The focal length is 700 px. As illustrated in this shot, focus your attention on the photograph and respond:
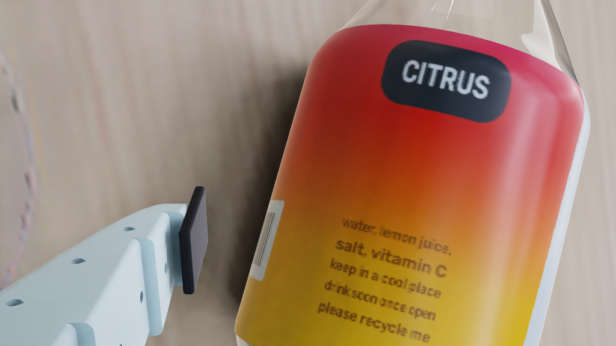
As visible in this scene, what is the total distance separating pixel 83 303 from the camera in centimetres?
7.0

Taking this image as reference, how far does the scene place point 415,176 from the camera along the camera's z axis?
0.439 feet

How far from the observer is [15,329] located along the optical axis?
0.213 feet

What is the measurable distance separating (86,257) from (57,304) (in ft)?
0.035

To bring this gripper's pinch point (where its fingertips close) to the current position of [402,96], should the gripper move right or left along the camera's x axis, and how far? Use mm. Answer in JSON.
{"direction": "right", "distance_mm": 19}

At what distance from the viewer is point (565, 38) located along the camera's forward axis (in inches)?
9.89

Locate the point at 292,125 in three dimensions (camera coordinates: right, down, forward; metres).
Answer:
(-0.004, -0.011, 0.162)

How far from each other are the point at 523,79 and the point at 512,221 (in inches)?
1.10

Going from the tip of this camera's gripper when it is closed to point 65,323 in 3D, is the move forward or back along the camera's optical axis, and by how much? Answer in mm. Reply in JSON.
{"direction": "back", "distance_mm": 40}

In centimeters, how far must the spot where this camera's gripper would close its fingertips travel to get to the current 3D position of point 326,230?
3.2

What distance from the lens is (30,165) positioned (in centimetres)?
14.7

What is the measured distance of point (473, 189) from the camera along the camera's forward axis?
0.437ft

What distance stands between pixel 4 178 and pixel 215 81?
0.176ft

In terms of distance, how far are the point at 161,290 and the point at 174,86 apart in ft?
0.277

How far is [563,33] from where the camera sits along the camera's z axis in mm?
250

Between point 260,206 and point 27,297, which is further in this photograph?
point 260,206

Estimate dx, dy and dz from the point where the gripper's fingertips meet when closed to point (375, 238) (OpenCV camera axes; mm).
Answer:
(14, 6, 27)

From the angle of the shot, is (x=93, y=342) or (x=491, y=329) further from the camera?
(x=491, y=329)

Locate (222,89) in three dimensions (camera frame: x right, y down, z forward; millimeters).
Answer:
(-21, -20, 172)

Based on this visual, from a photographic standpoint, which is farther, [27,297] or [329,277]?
[329,277]

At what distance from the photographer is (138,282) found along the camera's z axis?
0.084 metres

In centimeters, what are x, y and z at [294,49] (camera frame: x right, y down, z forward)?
(-0.4, -3.2, 18.4)

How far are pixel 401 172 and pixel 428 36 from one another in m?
0.028

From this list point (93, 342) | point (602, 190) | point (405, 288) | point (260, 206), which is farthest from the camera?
point (602, 190)

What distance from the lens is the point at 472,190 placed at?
0.133m

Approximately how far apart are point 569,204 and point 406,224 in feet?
0.133

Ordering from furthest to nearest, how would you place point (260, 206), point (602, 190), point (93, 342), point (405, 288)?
point (602, 190) → point (260, 206) → point (405, 288) → point (93, 342)
